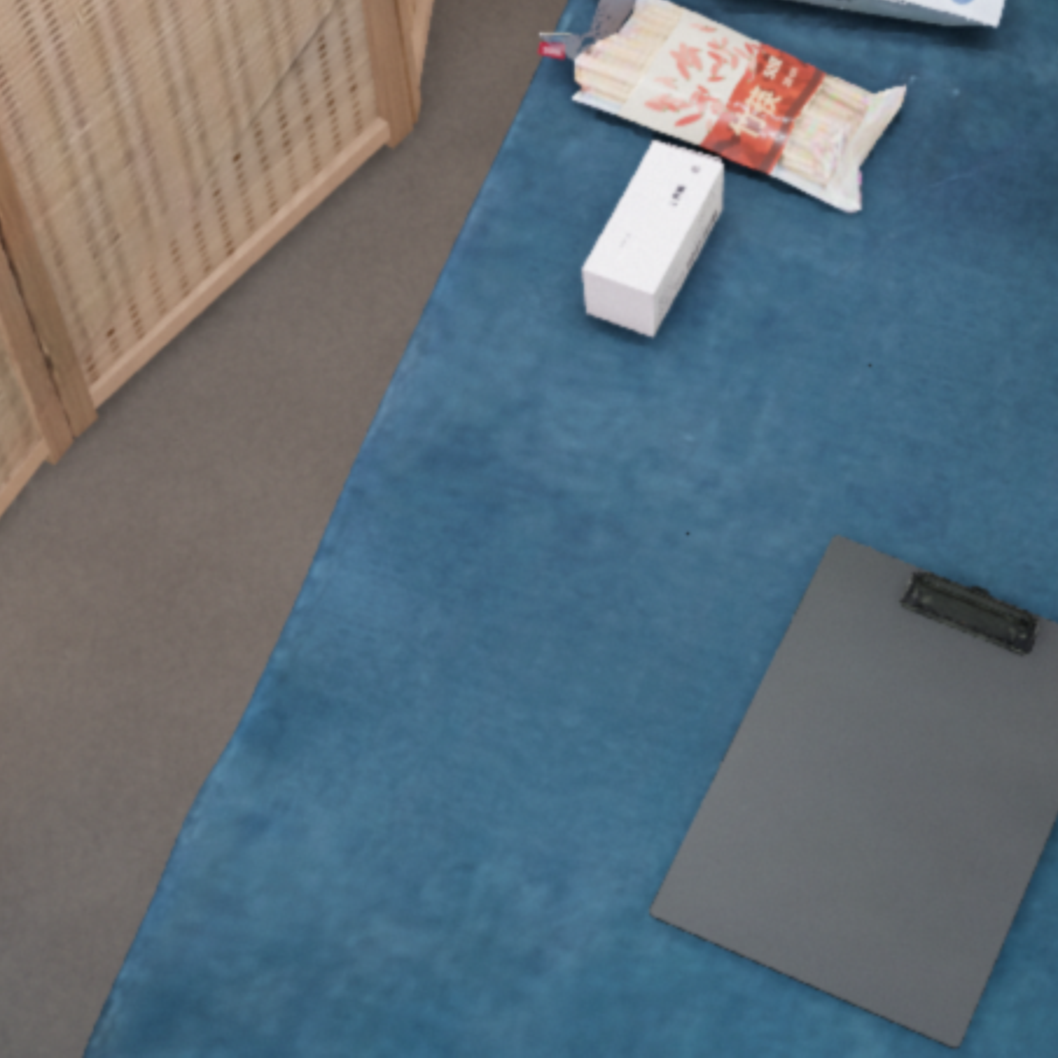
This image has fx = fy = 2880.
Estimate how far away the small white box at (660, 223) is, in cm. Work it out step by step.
Real size ≈ 14.4 cm
Edge pixels: (609, 319), (699, 151)
Size in the image = √((699 − 609)² + (319 − 151)²) = 191 px
Distance from the camera = focal length × real size ÷ size in the image = 2880 × 14.4 ÷ 191 = 217.1 cm
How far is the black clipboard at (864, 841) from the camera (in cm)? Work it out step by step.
Real size ≈ 31.4 cm
Edge pixels: (802, 983), (976, 586)
Size in the image = √((976 − 802)² + (983 − 586)²) = 433 px
Distance from the camera = focal length × real size ÷ size in the image = 2880 × 31.4 ÷ 433 = 208.8 cm
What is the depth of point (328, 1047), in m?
1.890
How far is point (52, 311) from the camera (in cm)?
277.6
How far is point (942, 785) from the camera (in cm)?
198.3
